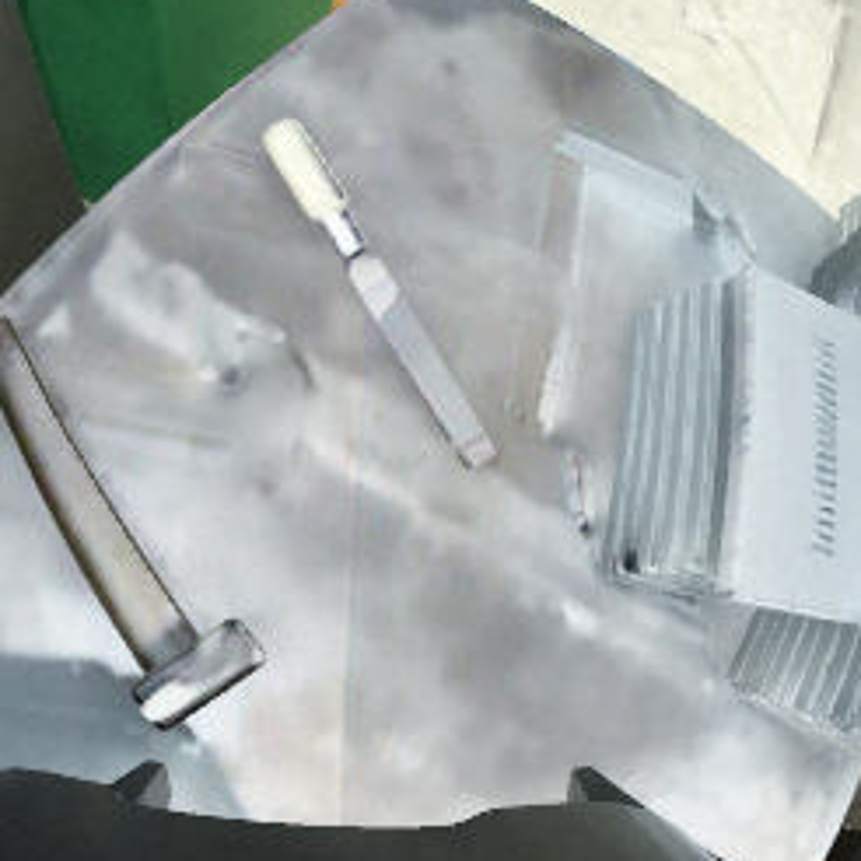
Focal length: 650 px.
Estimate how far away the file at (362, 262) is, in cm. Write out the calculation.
Physical size ≈ 23.6 cm
Edges: (274, 122), (486, 460)
Size in pixels = √((486 − 274)² + (460 − 122)²) = 399 px
Depth = focal length × physical size / size in pixels = 650 × 23.6 / 399 = 38.4 cm
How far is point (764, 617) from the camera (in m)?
0.334
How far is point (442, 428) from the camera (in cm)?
35.1
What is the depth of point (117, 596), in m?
0.266
